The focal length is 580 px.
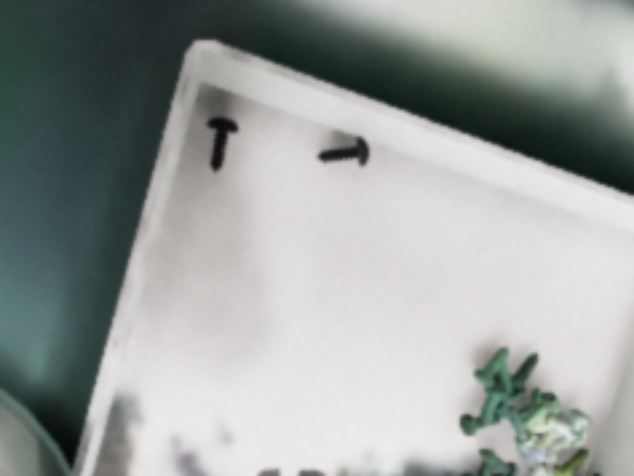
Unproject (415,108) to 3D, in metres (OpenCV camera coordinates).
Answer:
(0.019, -0.025, 0.117)

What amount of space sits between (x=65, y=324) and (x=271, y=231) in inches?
1.64

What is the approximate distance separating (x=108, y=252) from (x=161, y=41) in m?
0.039

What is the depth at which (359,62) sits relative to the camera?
0.372ft

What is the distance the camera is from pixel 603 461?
13.3cm

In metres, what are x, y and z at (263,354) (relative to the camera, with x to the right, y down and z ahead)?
(-0.011, 0.023, 0.112)

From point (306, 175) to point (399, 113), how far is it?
2.2 cm

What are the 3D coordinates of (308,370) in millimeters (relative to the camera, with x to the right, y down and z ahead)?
(-2, 27, 115)

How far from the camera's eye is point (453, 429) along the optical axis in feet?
0.410

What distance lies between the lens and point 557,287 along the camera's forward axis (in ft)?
0.420

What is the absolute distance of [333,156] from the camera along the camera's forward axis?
109 millimetres

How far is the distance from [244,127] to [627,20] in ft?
0.275

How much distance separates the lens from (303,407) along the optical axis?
11.6cm

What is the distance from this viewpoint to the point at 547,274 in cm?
12.7

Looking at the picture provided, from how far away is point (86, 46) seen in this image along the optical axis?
10.0 centimetres

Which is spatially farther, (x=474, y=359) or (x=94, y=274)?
(x=474, y=359)

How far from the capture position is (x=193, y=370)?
10.9 centimetres

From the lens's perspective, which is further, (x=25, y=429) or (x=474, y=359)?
(x=474, y=359)

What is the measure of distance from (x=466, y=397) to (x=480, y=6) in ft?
0.261

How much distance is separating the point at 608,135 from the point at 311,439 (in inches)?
3.55
